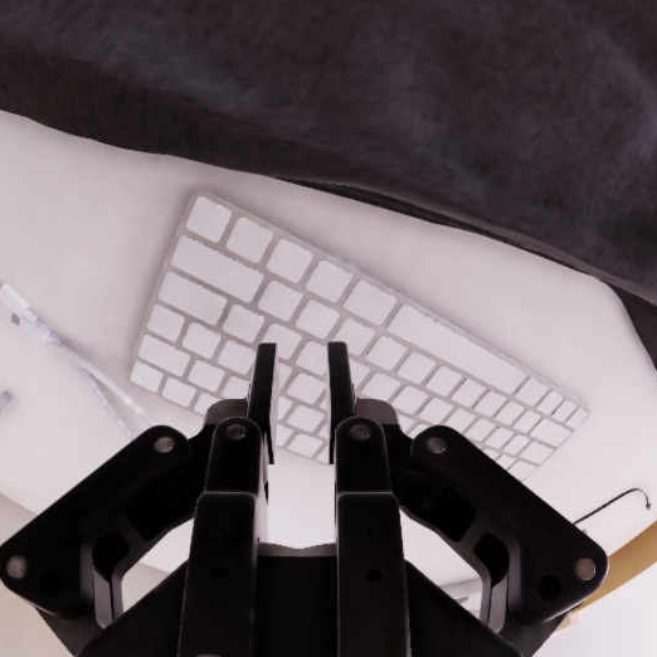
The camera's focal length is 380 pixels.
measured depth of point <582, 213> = 10.9 centimetres
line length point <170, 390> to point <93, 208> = 10.0 centimetres
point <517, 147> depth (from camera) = 10.2 centimetres
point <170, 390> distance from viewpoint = 18.6 centimetres
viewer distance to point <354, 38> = 8.5 centimetres
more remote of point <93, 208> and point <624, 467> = point <624, 467>
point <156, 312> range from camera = 16.3 centimetres
